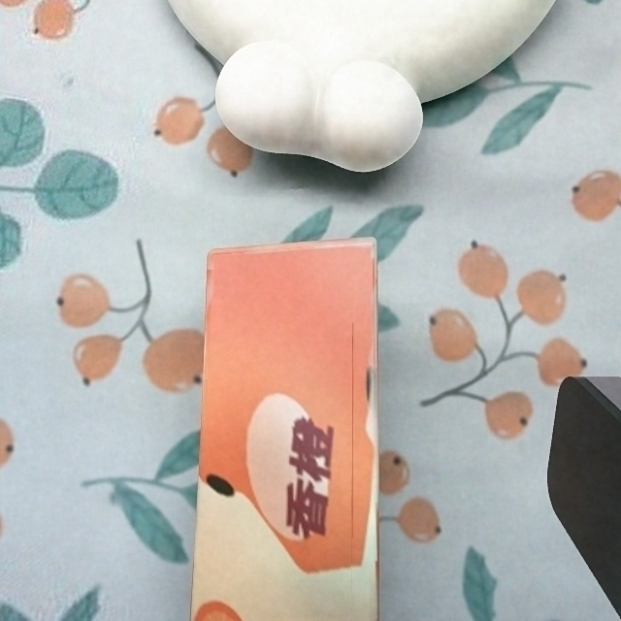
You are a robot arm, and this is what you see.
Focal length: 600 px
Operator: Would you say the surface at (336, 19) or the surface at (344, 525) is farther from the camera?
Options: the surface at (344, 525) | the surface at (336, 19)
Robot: the surface at (336, 19)
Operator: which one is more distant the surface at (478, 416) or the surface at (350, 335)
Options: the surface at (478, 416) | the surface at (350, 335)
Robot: the surface at (478, 416)
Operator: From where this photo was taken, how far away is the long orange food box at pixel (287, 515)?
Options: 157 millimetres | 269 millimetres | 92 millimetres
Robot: 157 millimetres
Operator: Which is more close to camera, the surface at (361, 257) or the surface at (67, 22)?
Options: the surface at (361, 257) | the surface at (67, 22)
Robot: the surface at (361, 257)
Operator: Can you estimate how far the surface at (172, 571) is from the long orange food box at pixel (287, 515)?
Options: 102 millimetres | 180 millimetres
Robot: 102 millimetres
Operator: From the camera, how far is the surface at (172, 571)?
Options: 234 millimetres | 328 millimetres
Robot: 234 millimetres
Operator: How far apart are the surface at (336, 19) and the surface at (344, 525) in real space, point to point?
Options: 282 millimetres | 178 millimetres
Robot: 178 millimetres
